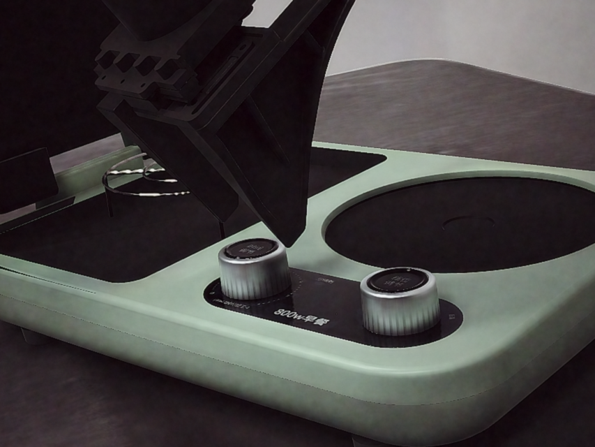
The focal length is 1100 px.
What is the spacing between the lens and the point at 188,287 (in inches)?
21.07

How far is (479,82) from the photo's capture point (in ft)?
3.664

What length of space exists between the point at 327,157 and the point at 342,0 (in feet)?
0.980

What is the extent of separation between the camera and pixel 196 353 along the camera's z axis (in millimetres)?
500

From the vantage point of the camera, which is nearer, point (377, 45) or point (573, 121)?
point (573, 121)

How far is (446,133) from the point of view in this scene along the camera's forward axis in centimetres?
95.2

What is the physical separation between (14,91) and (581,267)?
14.74 inches

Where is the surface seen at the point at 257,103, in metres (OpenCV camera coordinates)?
(-0.016, -0.049, 0.448)

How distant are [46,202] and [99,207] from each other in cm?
3.6

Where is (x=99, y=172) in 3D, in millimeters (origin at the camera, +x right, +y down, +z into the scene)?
(-131, -34, 724)

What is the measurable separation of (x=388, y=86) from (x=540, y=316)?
2.334 ft

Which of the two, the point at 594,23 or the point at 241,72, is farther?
the point at 594,23

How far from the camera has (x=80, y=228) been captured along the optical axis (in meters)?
0.671

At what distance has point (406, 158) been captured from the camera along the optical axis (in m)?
0.697

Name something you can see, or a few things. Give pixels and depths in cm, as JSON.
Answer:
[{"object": "round wire rack", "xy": [108, 172], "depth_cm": 66.7}]

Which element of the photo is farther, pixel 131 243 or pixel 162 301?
pixel 131 243

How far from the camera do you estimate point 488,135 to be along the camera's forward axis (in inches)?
36.61

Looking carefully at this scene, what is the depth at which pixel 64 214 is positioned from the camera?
26.85 inches
